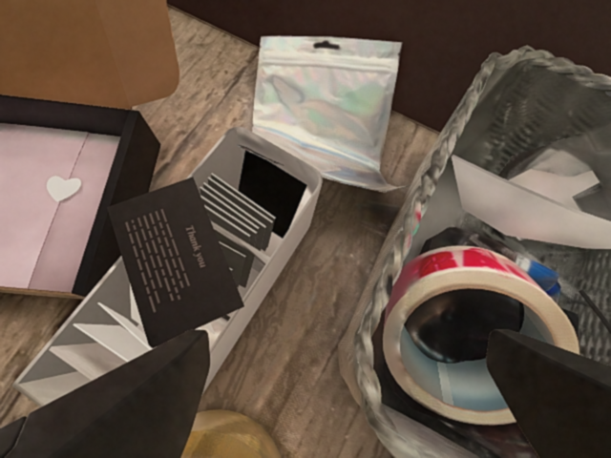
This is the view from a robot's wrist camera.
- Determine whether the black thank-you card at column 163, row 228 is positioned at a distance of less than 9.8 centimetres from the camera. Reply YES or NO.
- NO
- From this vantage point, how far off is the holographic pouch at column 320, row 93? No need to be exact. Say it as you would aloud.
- Thirty centimetres
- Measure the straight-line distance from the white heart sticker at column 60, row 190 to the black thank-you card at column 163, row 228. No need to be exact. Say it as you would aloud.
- Fifteen centimetres
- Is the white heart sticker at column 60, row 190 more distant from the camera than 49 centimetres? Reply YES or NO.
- NO
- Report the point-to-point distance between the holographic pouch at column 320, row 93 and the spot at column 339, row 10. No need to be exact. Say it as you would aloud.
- Eight centimetres
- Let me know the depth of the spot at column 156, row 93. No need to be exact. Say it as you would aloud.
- Twenty-four centimetres
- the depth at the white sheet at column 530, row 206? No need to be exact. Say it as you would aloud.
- Sixteen centimetres
